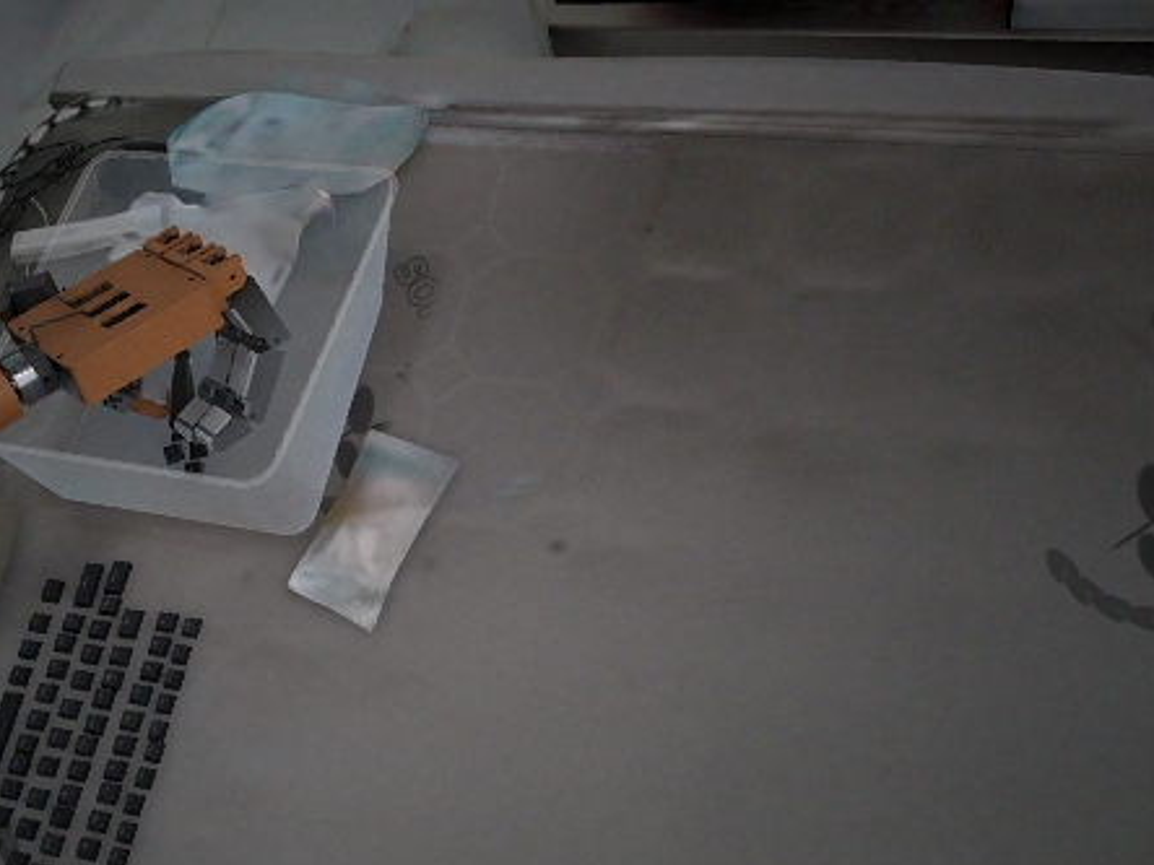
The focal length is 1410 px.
Distance of the white sachet from the lens?
a. 317 centimetres b. 188 centimetres c. 535 centimetres d. 111 centimetres

d.

longest dimension the white sachet
a. 15 centimetres b. 8 centimetres

a.

